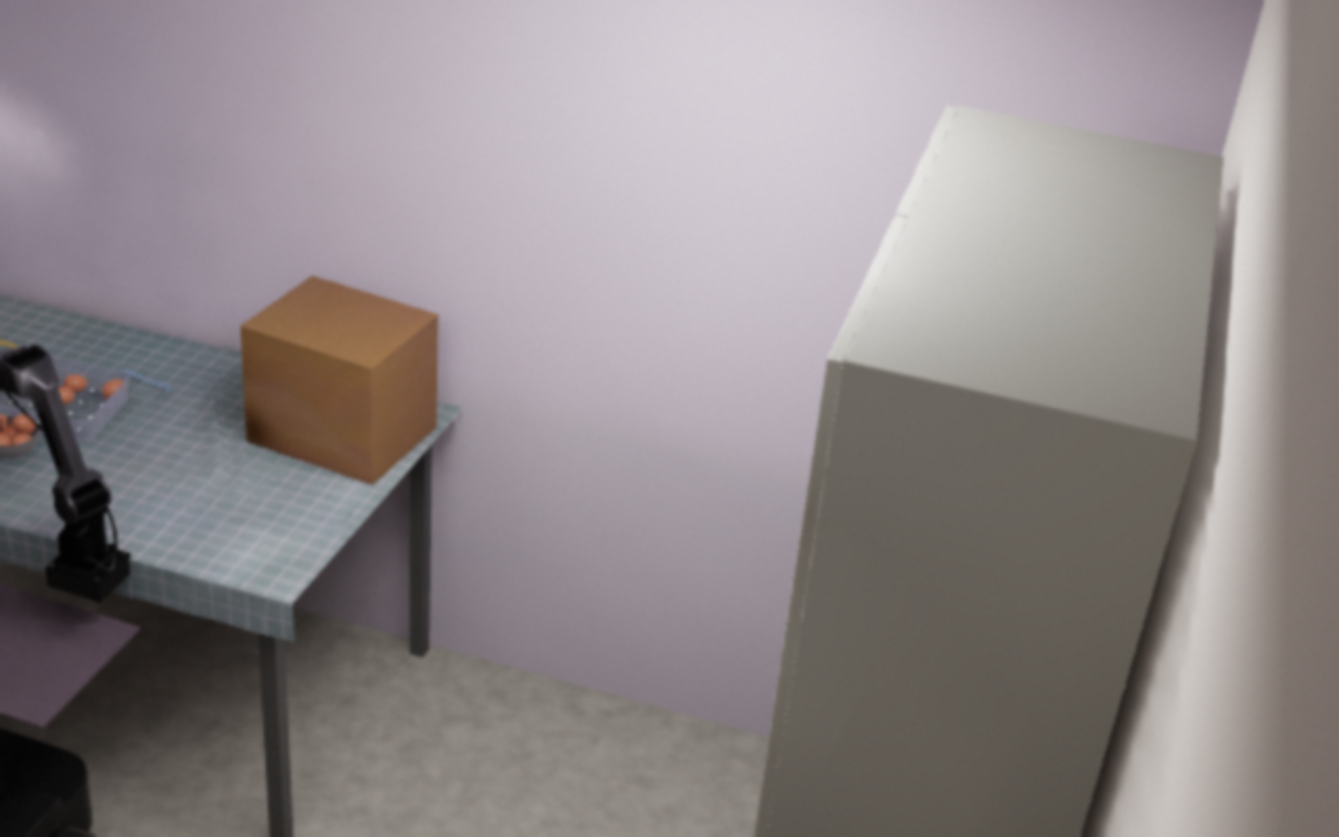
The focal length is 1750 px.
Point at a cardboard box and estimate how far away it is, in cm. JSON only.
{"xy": [331, 375], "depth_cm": 371.3}
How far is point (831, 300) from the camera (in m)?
3.683
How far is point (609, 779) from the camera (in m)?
4.178
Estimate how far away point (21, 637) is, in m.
3.528
